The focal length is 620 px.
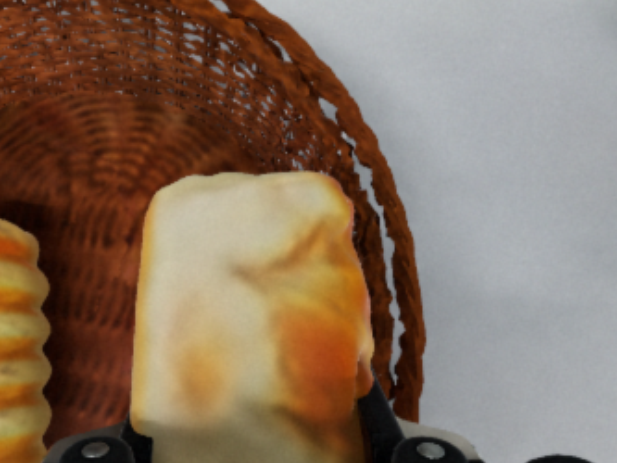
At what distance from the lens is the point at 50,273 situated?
248mm

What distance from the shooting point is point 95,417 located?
0.242 m

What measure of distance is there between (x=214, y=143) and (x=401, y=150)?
0.273 ft

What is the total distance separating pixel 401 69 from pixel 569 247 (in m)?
0.106

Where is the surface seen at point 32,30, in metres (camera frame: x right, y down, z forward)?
(-0.110, -0.080, 0.232)

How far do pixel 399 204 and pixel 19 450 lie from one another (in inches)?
5.82

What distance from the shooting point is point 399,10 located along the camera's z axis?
29.1cm

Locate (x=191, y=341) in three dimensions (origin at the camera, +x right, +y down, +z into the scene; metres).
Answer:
(-0.022, 0.020, 0.117)

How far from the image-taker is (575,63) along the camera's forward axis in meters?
0.296

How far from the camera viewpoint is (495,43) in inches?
11.56

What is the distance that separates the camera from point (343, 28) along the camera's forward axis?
28.6 cm

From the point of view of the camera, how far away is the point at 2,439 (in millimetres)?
200

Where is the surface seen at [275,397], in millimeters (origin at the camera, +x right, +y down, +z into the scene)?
(-7, 30, 118)

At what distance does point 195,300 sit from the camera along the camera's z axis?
0.382ft

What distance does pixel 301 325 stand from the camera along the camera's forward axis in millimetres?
120
